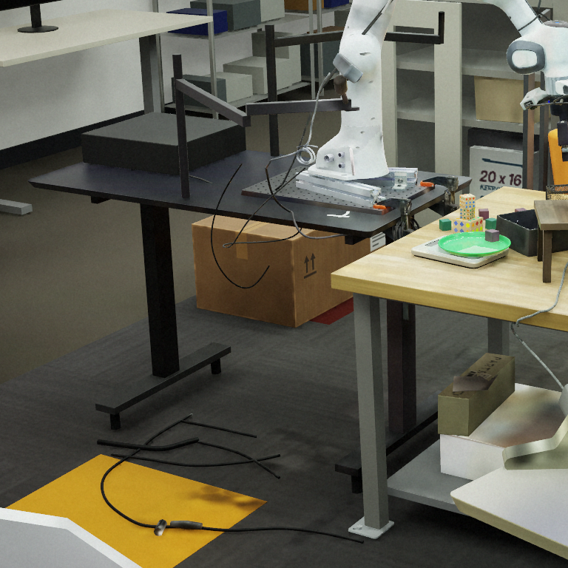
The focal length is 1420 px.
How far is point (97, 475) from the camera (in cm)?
400.0
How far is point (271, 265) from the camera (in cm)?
507.2
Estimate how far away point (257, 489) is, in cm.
390.3
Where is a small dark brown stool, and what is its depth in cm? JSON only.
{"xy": [549, 216], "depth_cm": 327.5}
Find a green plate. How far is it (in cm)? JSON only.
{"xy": [465, 247], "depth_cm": 344.1}
